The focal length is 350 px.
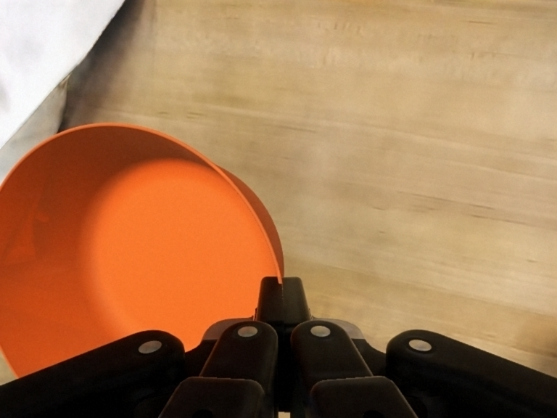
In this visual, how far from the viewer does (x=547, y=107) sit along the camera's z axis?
0.666 feet

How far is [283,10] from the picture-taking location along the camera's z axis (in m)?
0.230

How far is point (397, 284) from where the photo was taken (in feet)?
0.774

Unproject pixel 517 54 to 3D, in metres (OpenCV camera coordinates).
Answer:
(0.138, -0.089, 0.203)

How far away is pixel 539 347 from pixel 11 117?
380 millimetres

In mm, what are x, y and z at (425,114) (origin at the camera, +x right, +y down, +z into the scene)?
(91, -59, 218)

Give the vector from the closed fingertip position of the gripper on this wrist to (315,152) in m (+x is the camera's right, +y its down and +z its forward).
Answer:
(0.024, -0.070, 0.120)

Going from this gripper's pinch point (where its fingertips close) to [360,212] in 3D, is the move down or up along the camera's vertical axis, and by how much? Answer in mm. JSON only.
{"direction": "up", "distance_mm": 29}

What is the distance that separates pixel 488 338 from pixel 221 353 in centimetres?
22.6

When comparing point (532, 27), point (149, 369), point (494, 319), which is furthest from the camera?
point (494, 319)

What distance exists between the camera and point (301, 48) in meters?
0.231

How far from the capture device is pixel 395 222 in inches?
9.09

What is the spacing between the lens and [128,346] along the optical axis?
6.6 cm

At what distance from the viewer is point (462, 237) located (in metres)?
0.223

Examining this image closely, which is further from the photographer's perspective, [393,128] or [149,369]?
[393,128]

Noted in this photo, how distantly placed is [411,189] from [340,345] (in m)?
0.180

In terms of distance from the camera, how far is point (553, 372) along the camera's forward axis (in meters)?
0.220

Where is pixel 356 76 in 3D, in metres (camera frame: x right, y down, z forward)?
(0.050, -0.085, 0.225)

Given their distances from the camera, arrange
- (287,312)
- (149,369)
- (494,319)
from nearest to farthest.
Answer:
(149,369)
(287,312)
(494,319)

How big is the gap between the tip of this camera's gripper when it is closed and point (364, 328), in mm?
149

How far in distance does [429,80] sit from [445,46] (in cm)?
2.1

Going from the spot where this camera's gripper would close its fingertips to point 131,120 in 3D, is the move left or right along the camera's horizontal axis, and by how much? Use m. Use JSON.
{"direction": "left", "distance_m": 0.112}

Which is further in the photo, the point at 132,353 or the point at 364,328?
the point at 364,328

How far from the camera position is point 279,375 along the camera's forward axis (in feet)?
0.266

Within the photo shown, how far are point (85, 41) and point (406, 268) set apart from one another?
26.1 cm

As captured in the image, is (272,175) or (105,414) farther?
(272,175)
